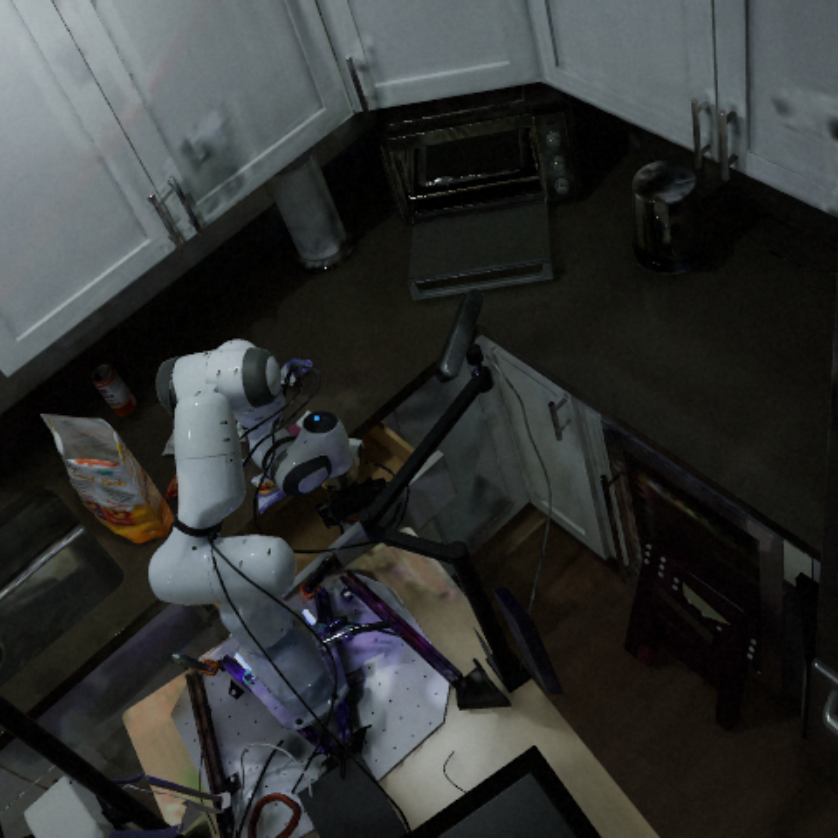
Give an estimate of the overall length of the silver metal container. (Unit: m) Around 0.22 meters
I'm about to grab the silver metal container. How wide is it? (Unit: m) Around 0.15 meters
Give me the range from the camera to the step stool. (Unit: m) Around 2.70 meters
